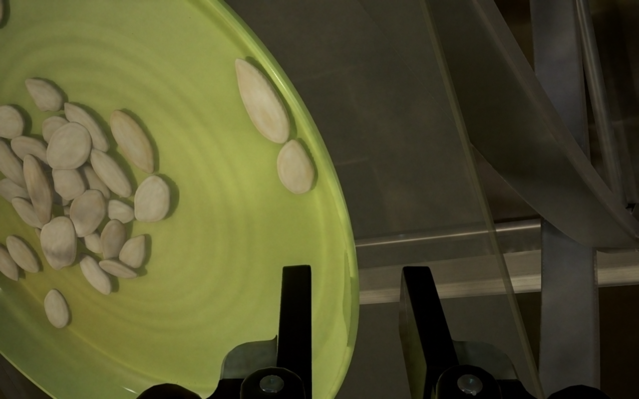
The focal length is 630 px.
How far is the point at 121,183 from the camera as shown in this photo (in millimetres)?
197

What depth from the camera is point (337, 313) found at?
180mm

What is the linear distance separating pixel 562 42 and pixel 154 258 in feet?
1.660

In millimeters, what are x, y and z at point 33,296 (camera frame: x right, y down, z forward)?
(-114, 39, 253)

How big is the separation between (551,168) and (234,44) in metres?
0.233

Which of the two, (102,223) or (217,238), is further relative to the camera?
(102,223)

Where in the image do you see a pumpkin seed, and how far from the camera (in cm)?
(90, 180), 20.2 cm

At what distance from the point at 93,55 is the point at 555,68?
50.3 cm

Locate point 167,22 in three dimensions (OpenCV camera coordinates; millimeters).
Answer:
(-40, -46, 165)

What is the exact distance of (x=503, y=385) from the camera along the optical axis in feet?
0.421

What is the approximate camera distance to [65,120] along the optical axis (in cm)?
19.5

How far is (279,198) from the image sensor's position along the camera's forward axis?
17.5 centimetres

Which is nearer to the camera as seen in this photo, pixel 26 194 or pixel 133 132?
pixel 133 132

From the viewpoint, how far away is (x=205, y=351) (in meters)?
0.221

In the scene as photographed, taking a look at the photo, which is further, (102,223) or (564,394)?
(102,223)

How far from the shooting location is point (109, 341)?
244 mm

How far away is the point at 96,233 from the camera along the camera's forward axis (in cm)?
21.4

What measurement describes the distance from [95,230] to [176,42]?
0.080 meters
